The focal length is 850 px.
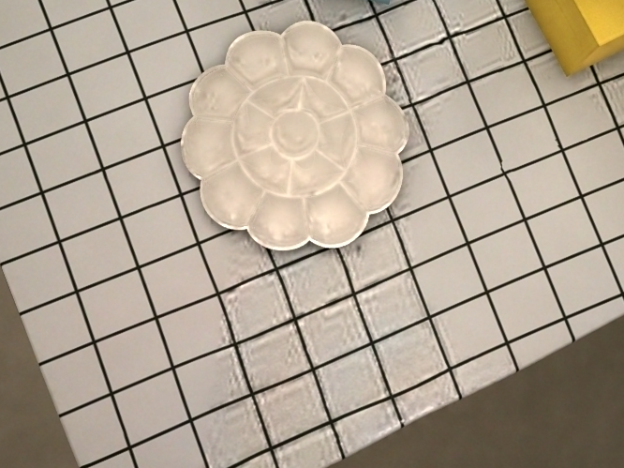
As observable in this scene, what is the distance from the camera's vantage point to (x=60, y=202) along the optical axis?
63.8 cm

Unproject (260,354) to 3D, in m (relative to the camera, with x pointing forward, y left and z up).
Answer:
(0.629, 0.039, -0.090)

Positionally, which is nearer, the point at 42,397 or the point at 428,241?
the point at 428,241

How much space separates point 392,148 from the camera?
641 mm

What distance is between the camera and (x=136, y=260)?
24.98 inches

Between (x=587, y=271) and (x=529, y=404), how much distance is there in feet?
2.504

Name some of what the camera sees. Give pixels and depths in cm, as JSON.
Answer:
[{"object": "white plastic paint palette", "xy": [281, 144], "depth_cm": 63.8}]

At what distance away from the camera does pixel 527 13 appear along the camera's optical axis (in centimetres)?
66.8

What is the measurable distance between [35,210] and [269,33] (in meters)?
0.222

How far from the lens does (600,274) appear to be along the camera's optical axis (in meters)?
0.645

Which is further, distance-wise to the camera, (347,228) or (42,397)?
(42,397)

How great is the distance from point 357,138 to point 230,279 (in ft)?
0.468

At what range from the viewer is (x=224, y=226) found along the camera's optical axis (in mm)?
625

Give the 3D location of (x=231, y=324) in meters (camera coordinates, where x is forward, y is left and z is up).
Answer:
(0.630, 0.060, -0.068)

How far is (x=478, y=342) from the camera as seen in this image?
63.6cm

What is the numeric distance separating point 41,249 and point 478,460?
91.6 centimetres

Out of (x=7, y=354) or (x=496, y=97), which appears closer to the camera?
(x=496, y=97)

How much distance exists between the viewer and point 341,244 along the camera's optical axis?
2.054 ft
